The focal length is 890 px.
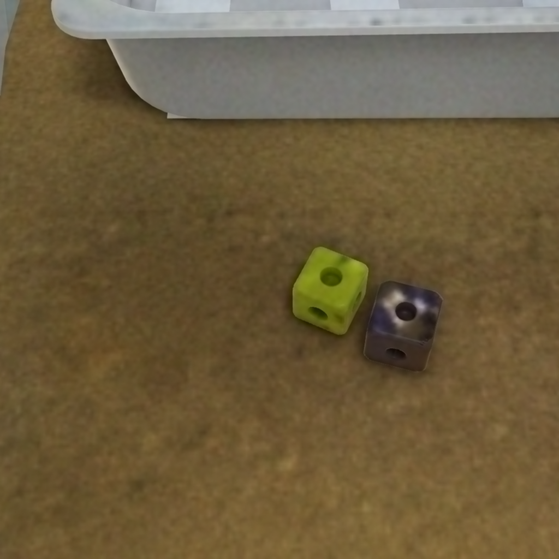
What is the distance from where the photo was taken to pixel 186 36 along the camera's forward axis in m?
0.503

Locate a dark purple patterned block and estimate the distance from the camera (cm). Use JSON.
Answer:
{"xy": [410, 331], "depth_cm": 47.2}

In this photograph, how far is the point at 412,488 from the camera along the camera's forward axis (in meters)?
0.464

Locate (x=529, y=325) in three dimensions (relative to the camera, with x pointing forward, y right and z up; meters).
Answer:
(0.512, 0.143, -0.026)

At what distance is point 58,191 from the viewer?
567 millimetres

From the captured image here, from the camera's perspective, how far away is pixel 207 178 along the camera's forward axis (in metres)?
0.570

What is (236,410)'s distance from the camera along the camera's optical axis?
0.488 meters

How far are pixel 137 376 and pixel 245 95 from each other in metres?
0.194

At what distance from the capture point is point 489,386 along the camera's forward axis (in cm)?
49.3

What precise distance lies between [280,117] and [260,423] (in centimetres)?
21.4

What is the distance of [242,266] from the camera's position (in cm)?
53.6

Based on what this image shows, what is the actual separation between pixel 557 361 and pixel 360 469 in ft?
0.424

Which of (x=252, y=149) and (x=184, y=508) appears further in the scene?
(x=252, y=149)

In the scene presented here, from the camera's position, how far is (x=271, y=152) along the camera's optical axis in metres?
0.580

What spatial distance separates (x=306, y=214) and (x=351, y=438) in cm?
14.9

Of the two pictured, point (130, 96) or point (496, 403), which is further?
point (130, 96)

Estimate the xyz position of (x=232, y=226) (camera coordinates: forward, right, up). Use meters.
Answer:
(0.551, -0.029, 0.033)

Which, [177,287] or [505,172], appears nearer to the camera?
[177,287]

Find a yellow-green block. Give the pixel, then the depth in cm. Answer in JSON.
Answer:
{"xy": [334, 308], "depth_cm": 48.5}
